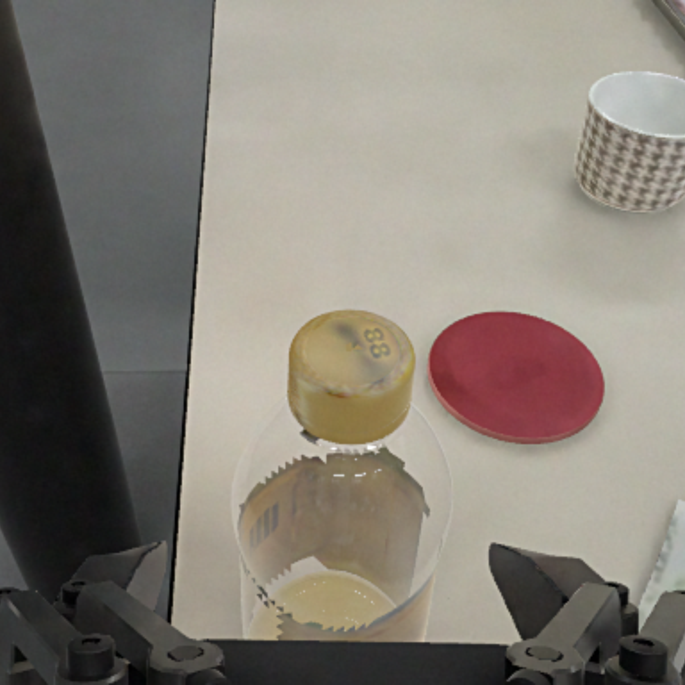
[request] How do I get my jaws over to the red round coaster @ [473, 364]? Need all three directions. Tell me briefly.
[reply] Go 8.5 centimetres to the right, 3.5 centimetres up and 19.5 centimetres forward.
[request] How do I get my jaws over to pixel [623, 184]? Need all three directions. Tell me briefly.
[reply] Go 19.5 centimetres to the right, 13.9 centimetres up and 27.9 centimetres forward.
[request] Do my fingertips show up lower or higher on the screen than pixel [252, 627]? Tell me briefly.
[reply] The fingertips are higher in the 2D image.
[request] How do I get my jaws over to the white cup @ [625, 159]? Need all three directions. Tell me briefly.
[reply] Go 19.2 centimetres to the right, 15.3 centimetres up and 26.9 centimetres forward.
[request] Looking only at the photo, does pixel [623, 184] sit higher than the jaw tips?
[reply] Yes.
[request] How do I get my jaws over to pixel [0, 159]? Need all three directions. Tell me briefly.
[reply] Go 18.4 centimetres to the left, 15.3 centimetres up and 27.9 centimetres forward.
